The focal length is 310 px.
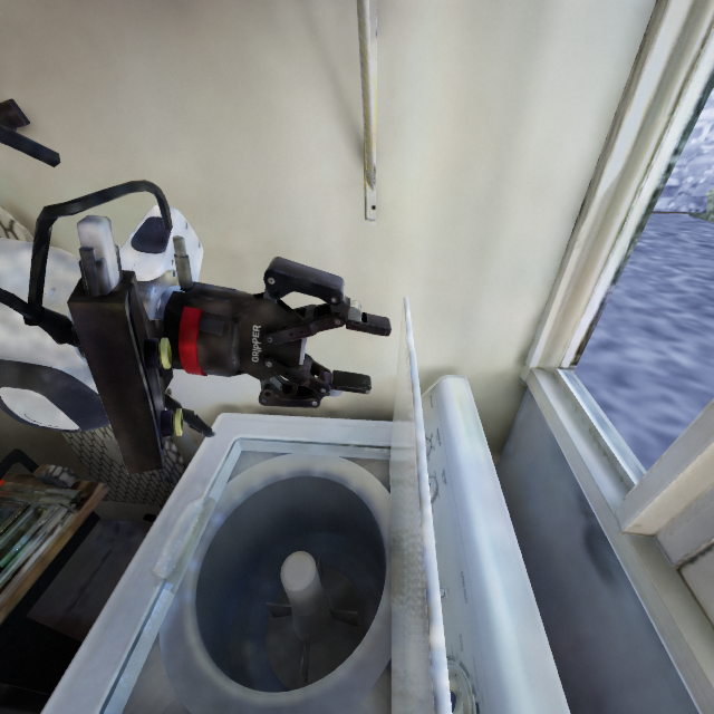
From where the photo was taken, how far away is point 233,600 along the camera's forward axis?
3.035ft

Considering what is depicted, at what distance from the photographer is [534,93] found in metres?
0.49

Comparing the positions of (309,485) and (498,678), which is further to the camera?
(309,485)

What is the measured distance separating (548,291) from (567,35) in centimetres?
41.2

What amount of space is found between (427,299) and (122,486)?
1.27 metres

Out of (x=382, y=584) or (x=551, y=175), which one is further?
(x=382, y=584)

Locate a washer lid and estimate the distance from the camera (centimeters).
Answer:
(427, 676), 18.7 centimeters

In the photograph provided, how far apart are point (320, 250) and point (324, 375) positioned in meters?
0.45

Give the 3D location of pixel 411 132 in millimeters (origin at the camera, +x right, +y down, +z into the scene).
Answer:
(93, -386, 530)

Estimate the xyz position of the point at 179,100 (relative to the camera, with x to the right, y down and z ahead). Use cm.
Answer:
(-30.8, -44.3, 53.3)

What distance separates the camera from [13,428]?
1173 millimetres

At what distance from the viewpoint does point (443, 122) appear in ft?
1.70

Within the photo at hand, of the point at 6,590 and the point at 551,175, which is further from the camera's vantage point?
the point at 6,590

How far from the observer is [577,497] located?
24.08 inches

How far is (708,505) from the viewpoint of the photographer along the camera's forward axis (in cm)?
38.2

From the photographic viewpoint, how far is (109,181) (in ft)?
2.04

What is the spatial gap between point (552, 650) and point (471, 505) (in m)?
0.52

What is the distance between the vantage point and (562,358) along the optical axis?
2.408 ft
